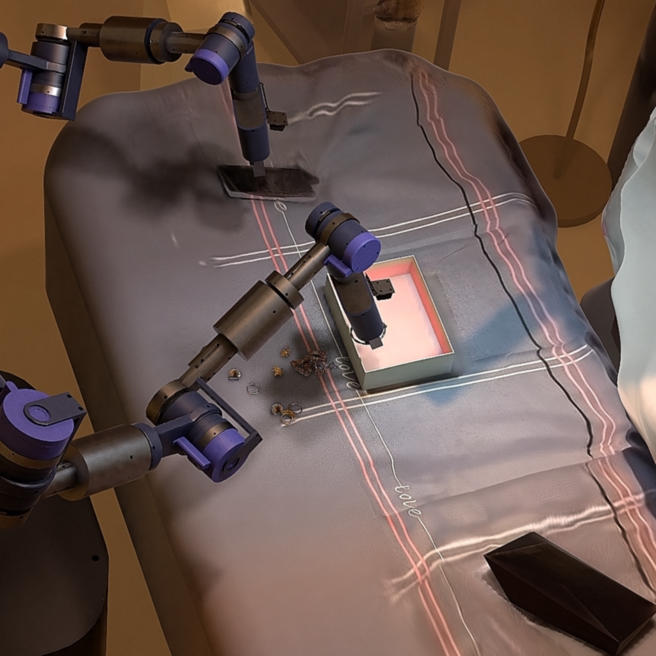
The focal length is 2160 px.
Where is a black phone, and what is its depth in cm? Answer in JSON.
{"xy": [281, 187], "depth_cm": 365.1}
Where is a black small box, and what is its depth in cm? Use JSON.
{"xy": [551, 581], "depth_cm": 316.3}
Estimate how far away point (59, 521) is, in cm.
360.0
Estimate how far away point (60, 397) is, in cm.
270.7
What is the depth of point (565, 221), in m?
4.60
